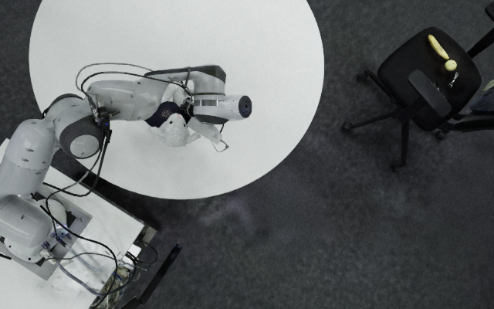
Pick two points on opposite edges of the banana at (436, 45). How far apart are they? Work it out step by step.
True size ≈ 15.0 cm
Edges: (428, 35), (446, 59)
Size in pixels = √((446 - 428)² + (59 - 35)²) = 30 px
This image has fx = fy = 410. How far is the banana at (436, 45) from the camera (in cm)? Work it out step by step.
Distance from the camera = focal length · true size / size in pixels = 410 · 15.0 / 30 = 205.0 cm
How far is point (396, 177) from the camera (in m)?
2.52
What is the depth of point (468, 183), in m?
2.58
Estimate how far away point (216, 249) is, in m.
2.29
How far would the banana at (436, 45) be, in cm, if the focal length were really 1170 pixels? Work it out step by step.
Distance from the camera = focal length · true size / size in pixels = 1170 · 15.0 / 30 = 585.0 cm
